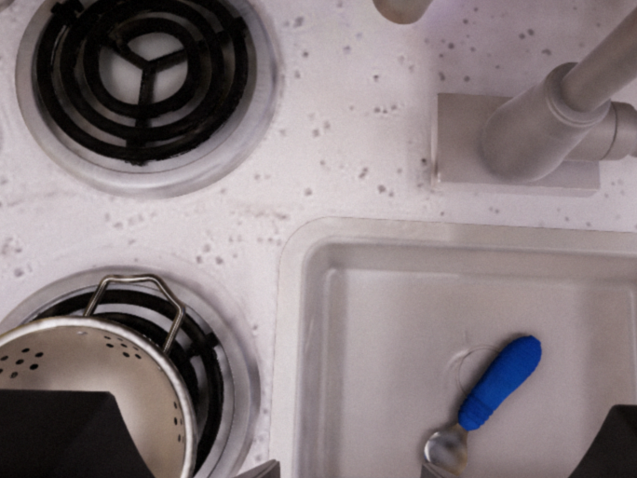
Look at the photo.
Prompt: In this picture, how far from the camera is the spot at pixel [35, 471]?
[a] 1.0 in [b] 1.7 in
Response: b

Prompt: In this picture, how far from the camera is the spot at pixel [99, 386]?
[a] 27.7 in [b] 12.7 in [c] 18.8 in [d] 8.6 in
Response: d

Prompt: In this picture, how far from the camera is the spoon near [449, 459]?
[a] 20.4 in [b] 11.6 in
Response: b

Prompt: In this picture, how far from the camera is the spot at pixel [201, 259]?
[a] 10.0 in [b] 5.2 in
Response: a

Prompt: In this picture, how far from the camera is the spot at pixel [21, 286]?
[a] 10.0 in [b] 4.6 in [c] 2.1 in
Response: a

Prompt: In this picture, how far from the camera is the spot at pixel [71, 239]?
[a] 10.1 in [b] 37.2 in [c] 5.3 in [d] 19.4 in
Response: a

